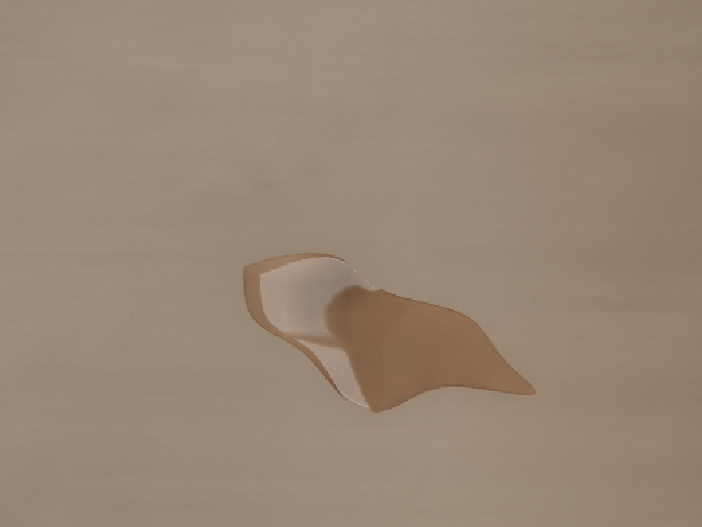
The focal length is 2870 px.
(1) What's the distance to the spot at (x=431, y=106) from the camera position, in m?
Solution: About 0.607 metres.
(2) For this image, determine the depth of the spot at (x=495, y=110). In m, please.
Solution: About 0.606 metres.
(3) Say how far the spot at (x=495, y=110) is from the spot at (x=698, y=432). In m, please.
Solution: About 0.080 metres.
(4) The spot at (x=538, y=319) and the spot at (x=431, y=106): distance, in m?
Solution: About 0.050 metres.
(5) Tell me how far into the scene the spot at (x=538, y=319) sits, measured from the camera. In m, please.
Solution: About 0.602 metres.
